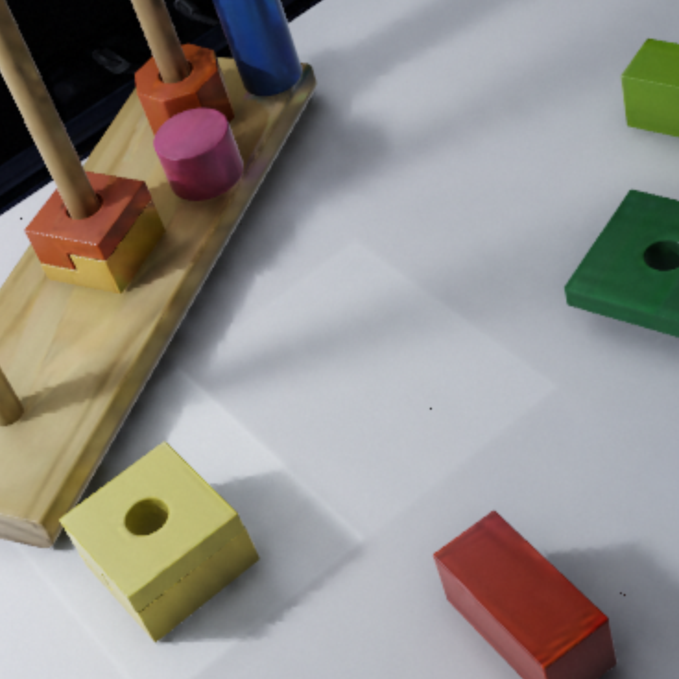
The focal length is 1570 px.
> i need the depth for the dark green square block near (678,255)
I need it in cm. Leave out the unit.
62.7
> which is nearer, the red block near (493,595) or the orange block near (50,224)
red block
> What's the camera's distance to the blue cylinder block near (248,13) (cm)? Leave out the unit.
71.2
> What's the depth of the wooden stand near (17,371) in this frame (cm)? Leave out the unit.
65.8
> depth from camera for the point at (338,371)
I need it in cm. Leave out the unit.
64.4
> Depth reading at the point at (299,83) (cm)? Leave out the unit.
74.9
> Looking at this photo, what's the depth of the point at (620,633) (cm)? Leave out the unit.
53.4
